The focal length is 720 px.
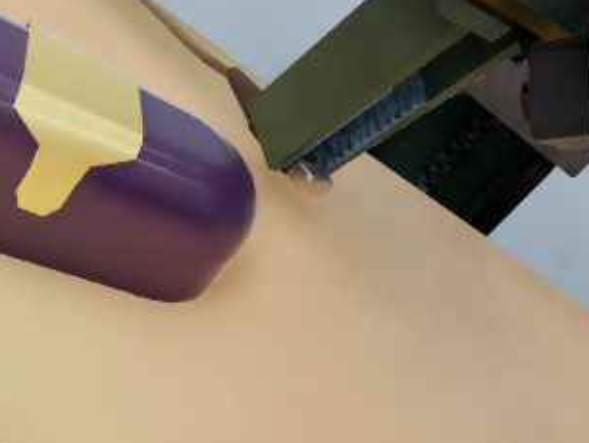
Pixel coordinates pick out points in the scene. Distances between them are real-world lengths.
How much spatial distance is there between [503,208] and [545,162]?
0.050 meters

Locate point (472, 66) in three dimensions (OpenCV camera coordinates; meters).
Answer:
(0.051, -0.044, 0.201)

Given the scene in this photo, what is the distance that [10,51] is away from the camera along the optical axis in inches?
5.35

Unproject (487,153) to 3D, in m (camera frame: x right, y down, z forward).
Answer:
(0.161, -0.057, 0.584)

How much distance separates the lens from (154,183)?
0.144 meters

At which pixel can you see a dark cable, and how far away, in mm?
[195, 51], 256 mm

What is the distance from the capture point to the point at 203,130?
0.533ft

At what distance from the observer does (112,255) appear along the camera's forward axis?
15.0cm

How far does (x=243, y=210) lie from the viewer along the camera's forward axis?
0.158 metres

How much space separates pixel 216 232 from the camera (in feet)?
0.507

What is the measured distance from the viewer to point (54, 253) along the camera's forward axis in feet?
0.481

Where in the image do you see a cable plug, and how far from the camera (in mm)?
[310, 178], 220 mm

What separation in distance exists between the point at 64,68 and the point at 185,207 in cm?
3.5

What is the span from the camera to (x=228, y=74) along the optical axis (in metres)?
0.250

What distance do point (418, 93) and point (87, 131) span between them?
0.358 feet

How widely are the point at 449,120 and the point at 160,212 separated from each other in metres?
0.461
